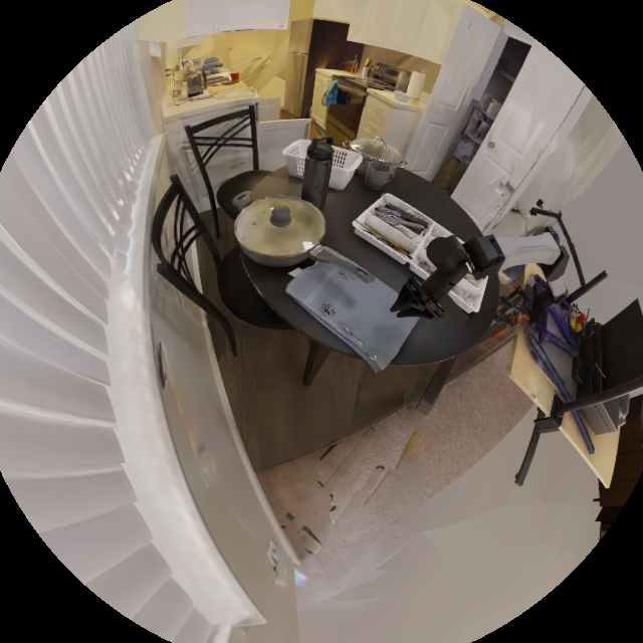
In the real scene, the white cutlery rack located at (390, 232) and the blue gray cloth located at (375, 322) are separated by 0.350 m, point to point.
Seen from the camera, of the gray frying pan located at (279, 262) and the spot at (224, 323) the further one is the spot at (224, 323).
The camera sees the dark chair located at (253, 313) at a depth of 0.938 m.
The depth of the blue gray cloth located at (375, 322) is 0.637 m.
